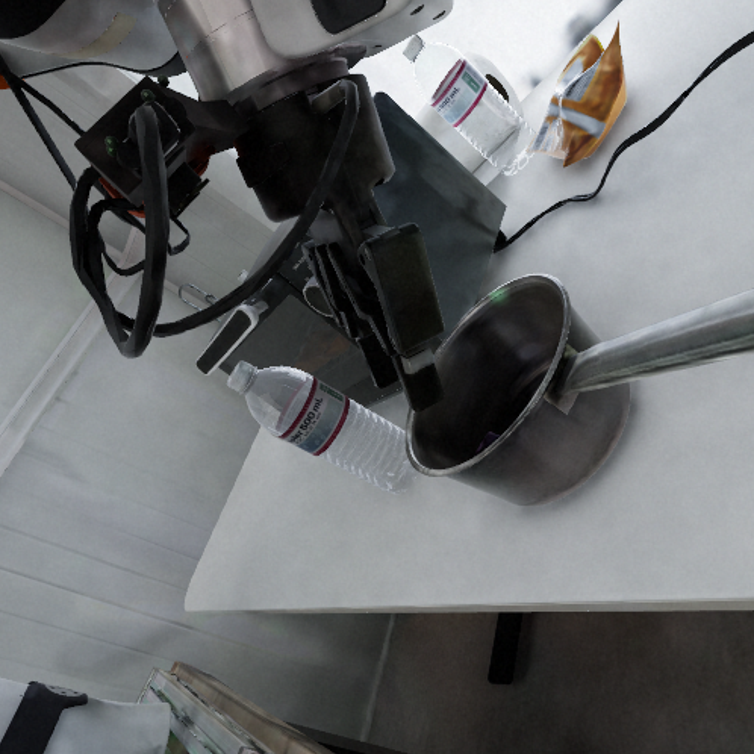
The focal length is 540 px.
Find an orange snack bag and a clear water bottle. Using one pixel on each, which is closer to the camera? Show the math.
Orange snack bag: at (582, 117), depth ≈ 54.3 cm
Clear water bottle: at (314, 418), depth ≈ 47.0 cm
Compare the depths: 47.0 < 54.3
Answer: clear water bottle
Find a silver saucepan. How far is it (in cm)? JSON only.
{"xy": [542, 356], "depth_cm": 43.0}
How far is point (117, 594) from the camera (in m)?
1.325
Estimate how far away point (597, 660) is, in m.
1.121
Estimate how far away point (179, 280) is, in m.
1.602
